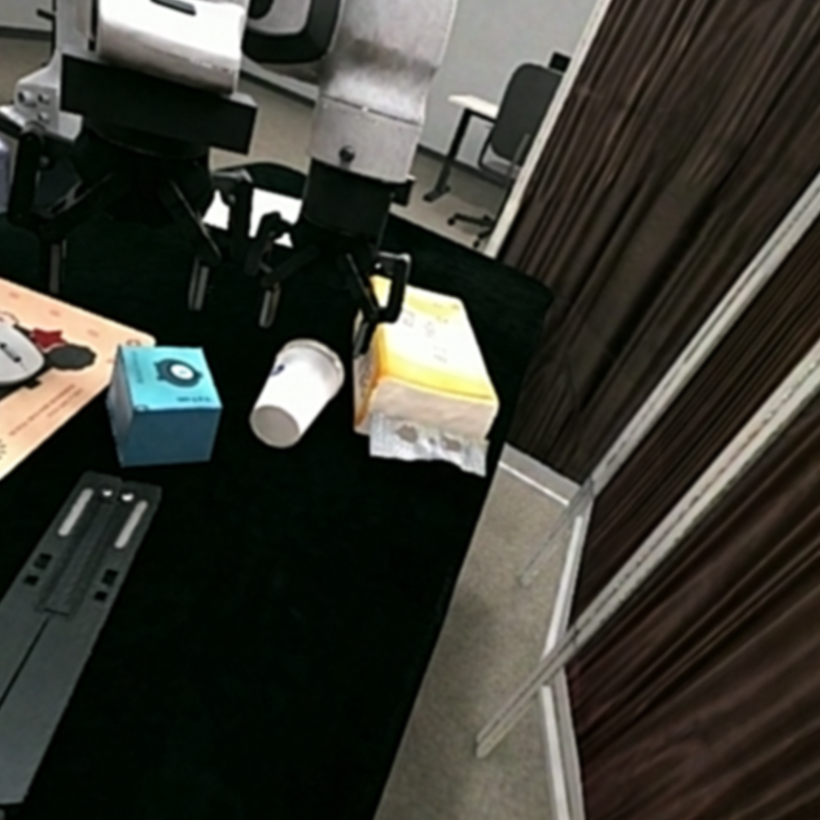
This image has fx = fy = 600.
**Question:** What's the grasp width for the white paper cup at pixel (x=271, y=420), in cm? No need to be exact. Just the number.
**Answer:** 6

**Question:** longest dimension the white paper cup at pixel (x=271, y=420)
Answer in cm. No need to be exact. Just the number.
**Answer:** 11

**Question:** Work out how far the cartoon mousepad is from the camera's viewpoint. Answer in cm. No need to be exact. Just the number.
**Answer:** 60

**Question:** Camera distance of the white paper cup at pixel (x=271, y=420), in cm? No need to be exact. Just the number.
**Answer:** 56

